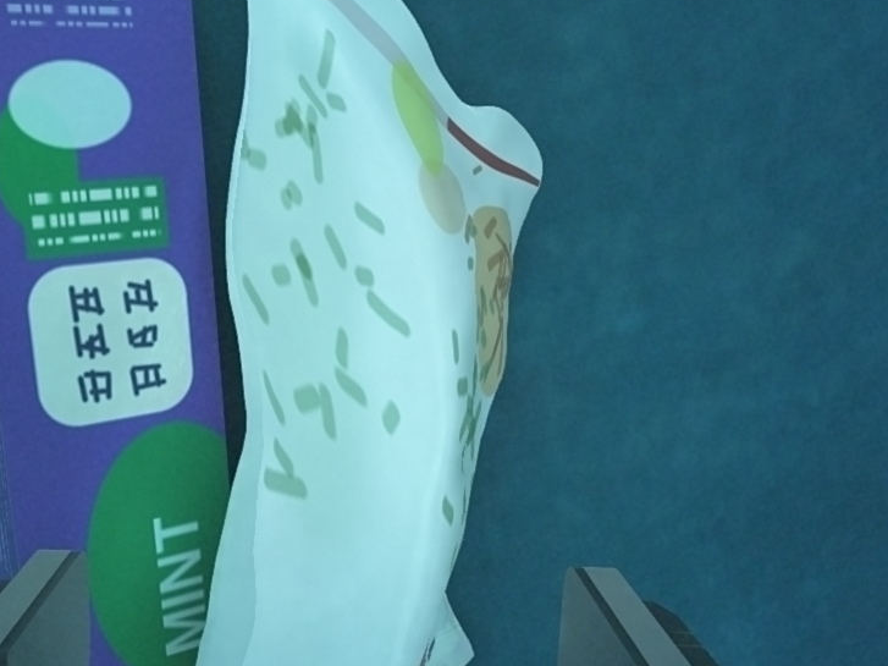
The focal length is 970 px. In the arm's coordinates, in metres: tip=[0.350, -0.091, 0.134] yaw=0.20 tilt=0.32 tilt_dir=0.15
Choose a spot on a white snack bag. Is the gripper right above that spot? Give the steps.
White snack bag: pixel (380, 337)
Where the gripper would land: (253, 511)
Error right in the image ≈ 0.021 m
Error up in the image ≈ 0.038 m
Image right, in the arm's axes = (cos(yaw), sin(yaw)) = (cos(0.20), sin(0.20)) = (0.980, 0.199)
Image up, in the arm's axes = (-sin(yaw), cos(yaw)) = (-0.199, 0.980)
Move = error right · image right + error up · image up = 0.021 · (0.980, 0.199) + 0.038 · (-0.199, 0.980) = (0.013, 0.041) m
Target = tip + move = (0.350, -0.091) + (0.013, 0.041) = (0.363, -0.050) m
Length of the move = √(0.013² + 0.041²) = 0.043 m
Lined up (within 0.02 m)? 0.043 ≥ 0.02, so no
